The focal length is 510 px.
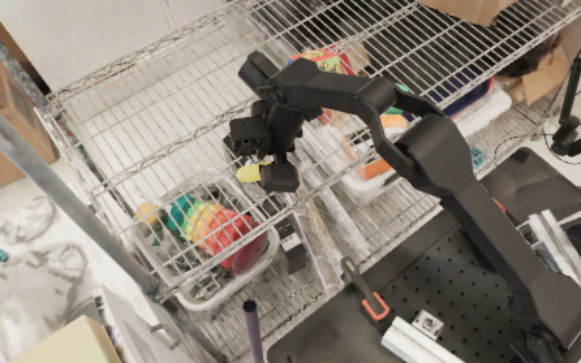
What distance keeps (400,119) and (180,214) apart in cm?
66.1

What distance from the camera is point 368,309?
77.6 centimetres

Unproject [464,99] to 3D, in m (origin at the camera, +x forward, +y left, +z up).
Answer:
(1.475, -0.519, 0.244)

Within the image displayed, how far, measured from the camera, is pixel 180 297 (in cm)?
135.0

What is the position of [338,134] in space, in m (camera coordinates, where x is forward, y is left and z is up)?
(1.524, -0.146, 0.141)

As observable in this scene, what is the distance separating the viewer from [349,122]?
154.5 cm

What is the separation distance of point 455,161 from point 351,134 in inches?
35.20

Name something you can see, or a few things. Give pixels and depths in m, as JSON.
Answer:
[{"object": "whitish roll", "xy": [358, 245], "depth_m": 1.465}]

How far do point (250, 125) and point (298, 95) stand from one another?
0.161m

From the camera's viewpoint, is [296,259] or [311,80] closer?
[311,80]

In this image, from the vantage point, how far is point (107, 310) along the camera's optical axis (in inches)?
28.37

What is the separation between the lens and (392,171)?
1431 millimetres

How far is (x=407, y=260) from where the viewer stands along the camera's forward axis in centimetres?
83.0

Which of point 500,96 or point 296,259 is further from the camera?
point 500,96

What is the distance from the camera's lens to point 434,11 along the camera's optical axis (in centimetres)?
163.5

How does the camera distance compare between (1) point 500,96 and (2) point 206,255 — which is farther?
(1) point 500,96

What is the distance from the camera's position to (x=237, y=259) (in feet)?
4.274

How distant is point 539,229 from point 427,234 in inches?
6.97
